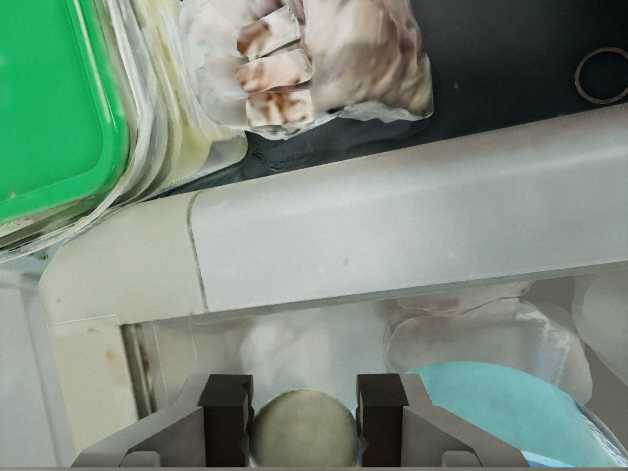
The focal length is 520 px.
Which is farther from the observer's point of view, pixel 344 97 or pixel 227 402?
pixel 344 97

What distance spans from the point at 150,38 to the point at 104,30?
0.271ft

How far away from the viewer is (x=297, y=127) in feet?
1.136

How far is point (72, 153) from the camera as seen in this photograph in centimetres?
28.5

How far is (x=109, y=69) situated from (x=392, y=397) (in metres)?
0.236

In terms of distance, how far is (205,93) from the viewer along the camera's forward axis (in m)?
0.322

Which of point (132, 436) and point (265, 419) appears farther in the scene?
point (265, 419)

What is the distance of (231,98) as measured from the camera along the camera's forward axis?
0.329 metres

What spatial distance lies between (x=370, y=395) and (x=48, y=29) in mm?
272

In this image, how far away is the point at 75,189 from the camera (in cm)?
28.0

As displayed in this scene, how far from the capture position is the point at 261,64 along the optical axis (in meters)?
0.327

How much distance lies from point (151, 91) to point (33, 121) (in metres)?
0.069

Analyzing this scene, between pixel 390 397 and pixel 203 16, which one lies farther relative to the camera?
pixel 203 16

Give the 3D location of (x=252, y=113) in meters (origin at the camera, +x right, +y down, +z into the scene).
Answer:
(-0.039, -0.077, 0.332)

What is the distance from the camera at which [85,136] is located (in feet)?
0.924

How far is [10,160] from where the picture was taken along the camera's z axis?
11.73 inches

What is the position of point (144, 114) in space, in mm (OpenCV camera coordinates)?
(-89, -63, 273)
